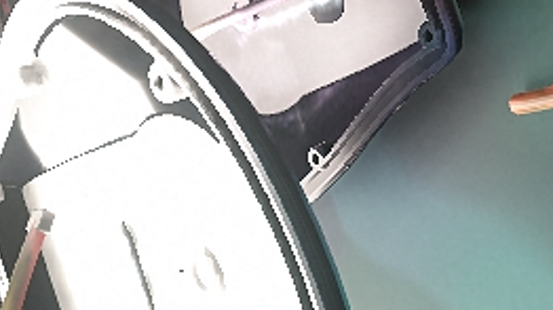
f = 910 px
Depth-wise, the spot at pixel <197, 15> or the hollow teardrop-shaped shell seen at <195, 209>: which comes first?

the hollow teardrop-shaped shell seen at <195, 209>

Depth-wise, the spot at pixel <302, 243> or the spot at pixel <131, 125>: which comes first?

the spot at pixel <302, 243>

Depth-wise, the spot at pixel <197, 182> or the spot at pixel <64, 270>: which comes first?

the spot at pixel <197, 182>

Depth-wise, the spot at pixel <193, 300> or the spot at pixel <490, 241>: which comes first?

the spot at pixel <193, 300>

Tell me the distance between the hollow teardrop-shaped shell seen at <195, 209> and the spot at pixel <302, 243>.

4.7 centimeters

